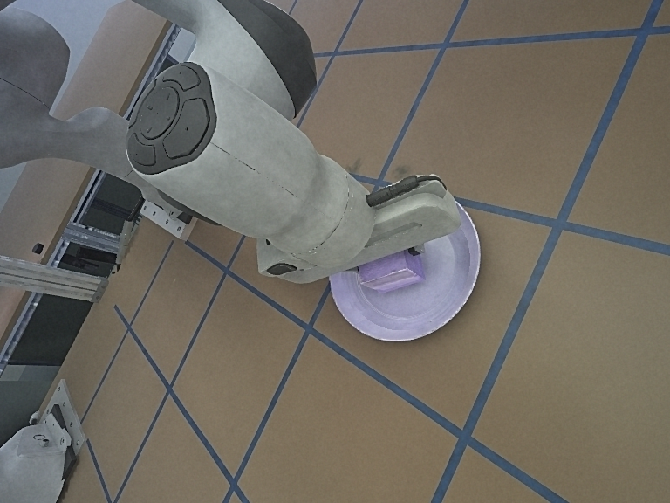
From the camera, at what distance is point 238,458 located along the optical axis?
1.659ft

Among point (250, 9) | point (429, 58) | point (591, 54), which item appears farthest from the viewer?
point (429, 58)

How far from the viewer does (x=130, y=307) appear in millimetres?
827

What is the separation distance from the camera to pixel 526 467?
317 millimetres

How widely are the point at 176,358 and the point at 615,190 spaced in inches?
28.93

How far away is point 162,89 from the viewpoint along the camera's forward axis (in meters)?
0.189

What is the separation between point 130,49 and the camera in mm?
1560

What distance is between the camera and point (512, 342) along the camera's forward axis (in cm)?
35.4

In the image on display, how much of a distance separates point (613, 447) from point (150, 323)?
80.5cm

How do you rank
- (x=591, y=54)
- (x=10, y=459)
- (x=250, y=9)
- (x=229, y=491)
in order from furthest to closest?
(x=10, y=459) > (x=229, y=491) > (x=591, y=54) > (x=250, y=9)

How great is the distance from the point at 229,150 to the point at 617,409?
379 millimetres

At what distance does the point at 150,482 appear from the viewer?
1.959ft

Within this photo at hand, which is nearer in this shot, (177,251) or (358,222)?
(358,222)

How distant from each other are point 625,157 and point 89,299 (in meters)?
1.149

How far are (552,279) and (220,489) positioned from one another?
0.544 metres

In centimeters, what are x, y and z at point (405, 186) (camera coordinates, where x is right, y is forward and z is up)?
(5.7, 27.1, 5.3)

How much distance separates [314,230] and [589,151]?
0.331 metres

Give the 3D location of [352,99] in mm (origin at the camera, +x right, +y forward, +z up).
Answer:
(31, 608, 275)

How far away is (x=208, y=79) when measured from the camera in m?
0.181

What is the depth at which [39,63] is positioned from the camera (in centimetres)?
51.4

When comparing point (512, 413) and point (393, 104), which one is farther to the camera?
point (393, 104)

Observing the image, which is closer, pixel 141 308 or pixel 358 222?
pixel 358 222

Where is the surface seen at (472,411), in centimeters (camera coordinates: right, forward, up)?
(14.6, 35.5, -17.0)
